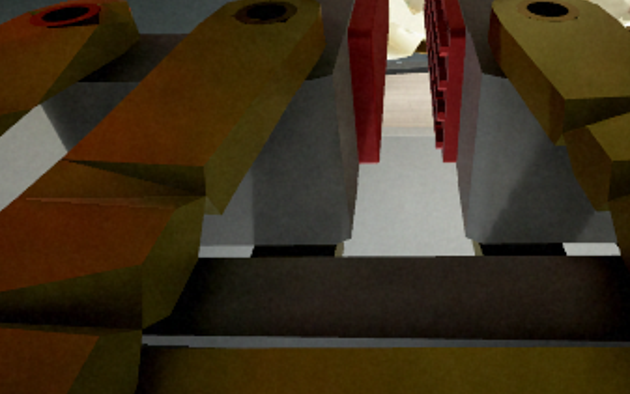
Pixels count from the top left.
The z-distance from the camera to point (114,221) is 24 mm.
Relative to the camera, point (255,98) sits at a depth of 31 mm.
Comparing point (165,251) and point (492,211), the smaller distance from the camera belongs to point (165,251).
The straight-line distance between point (486,370) and point (492,211) is 32 mm.
From the lens, point (597,34) is about 32 mm away.
Point (167,260) sits 24 mm from the camera.
The distance between the lens and point (486,370) is 21 mm.
